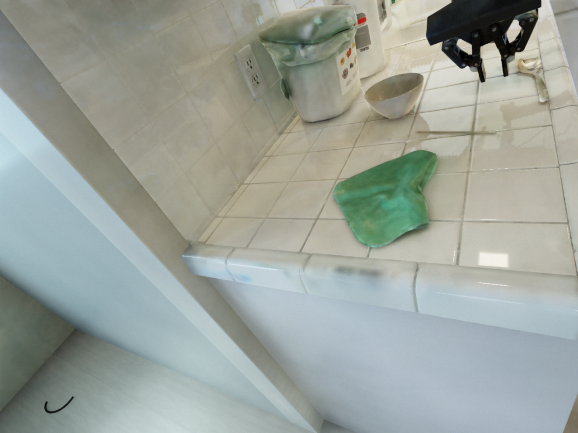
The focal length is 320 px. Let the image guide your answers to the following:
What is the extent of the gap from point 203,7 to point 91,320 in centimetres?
146.1

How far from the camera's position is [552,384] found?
0.437 m

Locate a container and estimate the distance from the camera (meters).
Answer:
(286, 50), 0.716 meters

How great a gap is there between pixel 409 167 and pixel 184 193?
0.419 meters

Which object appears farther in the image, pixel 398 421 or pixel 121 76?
pixel 398 421

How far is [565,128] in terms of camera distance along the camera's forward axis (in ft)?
1.620

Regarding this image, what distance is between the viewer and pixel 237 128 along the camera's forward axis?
2.484 ft

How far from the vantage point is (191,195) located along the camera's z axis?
0.648 meters

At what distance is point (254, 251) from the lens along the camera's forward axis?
21.88 inches

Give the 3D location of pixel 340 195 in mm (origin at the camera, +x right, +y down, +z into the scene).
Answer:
(92, -38, 571)

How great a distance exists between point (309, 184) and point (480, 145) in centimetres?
30.7

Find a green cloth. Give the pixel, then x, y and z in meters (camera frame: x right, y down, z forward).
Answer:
(378, 206), at (0.142, -0.015, 0.512)

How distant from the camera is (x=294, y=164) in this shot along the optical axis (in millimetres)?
735

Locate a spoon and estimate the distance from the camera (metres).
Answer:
(524, 65), 0.676 metres

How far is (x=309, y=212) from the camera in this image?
0.582 meters

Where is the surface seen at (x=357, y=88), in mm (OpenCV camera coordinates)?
(187, -352, 882)

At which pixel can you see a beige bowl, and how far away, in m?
(404, 92), 0.742 m

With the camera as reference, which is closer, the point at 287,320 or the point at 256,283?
the point at 256,283

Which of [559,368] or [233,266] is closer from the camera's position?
[559,368]

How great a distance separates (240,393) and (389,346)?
889 millimetres

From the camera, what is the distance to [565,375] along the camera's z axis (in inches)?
16.22
